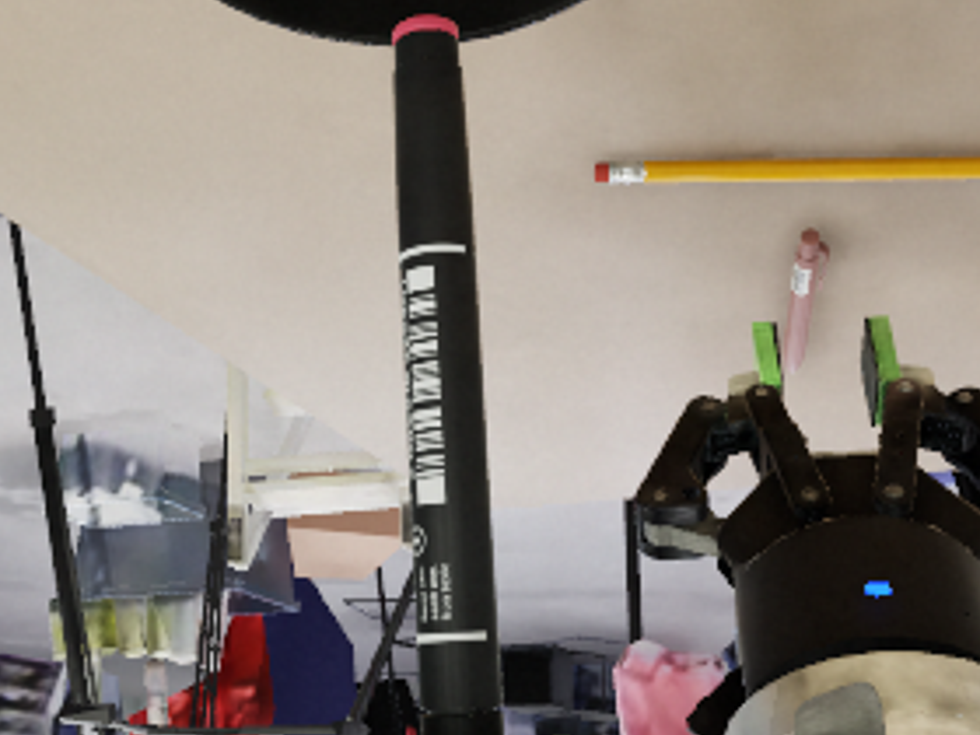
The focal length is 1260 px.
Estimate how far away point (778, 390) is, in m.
0.454
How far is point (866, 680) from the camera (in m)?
0.317
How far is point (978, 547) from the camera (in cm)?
38.4
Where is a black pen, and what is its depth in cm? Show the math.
Pixel: (449, 351)
Opposite edges: (420, 14), (462, 713)
Apparent span = sqrt((462 - 420)^2 + (713 - 14)^2) = 700 px
True span ≈ 9.4 cm
Distance = focal length * true span / apparent span = 1260 * 9.4 / 700 = 16.9 cm
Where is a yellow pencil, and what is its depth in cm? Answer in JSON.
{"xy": [960, 166], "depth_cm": 42.7}
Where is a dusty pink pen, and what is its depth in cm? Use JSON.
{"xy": [803, 260], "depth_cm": 48.8}
